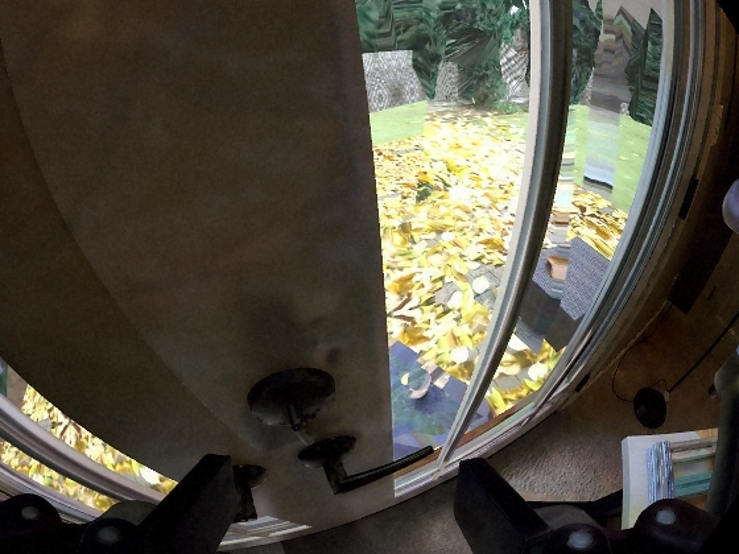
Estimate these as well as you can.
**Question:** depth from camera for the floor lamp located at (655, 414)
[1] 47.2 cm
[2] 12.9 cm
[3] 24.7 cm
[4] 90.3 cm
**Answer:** [4] 90.3 cm

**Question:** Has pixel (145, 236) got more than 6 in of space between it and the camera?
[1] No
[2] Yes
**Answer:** [1] No

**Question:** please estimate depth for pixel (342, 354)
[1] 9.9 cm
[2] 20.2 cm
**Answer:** [2] 20.2 cm

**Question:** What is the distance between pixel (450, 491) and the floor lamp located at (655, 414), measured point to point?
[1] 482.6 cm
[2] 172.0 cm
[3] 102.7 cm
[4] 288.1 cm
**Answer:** [3] 102.7 cm

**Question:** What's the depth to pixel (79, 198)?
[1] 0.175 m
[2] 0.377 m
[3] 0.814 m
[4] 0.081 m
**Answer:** [4] 0.081 m

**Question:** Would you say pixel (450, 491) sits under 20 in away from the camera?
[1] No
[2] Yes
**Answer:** [1] No

